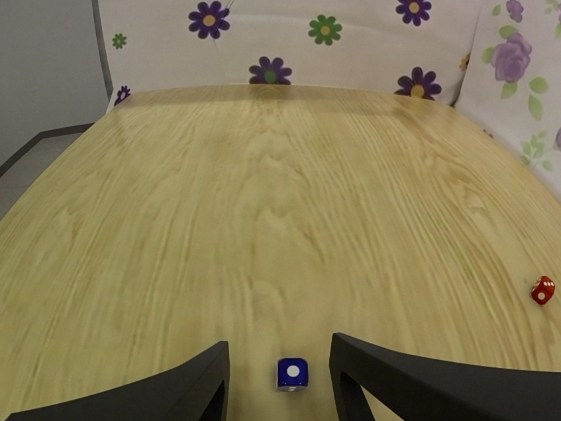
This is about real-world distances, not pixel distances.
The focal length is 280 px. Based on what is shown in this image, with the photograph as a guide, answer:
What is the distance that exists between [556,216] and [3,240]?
52.9 cm

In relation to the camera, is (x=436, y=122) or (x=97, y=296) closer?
(x=97, y=296)

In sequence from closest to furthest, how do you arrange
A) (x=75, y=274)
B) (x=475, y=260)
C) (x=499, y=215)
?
1. (x=75, y=274)
2. (x=475, y=260)
3. (x=499, y=215)

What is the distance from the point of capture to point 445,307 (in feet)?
0.437

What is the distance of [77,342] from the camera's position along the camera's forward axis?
10.5cm

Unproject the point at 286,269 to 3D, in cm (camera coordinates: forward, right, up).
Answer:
(15.3, 0.3, -3.2)

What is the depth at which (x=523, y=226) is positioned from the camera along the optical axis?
18.9 centimetres

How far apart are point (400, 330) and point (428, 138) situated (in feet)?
0.862

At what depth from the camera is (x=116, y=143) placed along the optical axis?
27.1cm

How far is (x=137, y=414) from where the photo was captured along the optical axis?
0.029 m

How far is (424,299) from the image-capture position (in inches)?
5.44

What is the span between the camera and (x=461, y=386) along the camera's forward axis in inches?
1.21

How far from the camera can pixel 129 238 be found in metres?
0.164

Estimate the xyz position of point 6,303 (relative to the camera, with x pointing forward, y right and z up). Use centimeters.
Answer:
(11.0, -17.2, -5.9)

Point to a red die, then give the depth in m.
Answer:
[543, 293], 0.124 m

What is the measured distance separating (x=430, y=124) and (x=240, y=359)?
378 mm

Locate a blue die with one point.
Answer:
[286, 371]

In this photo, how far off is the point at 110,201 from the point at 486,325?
0.885 ft

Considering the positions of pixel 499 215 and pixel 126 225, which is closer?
pixel 126 225
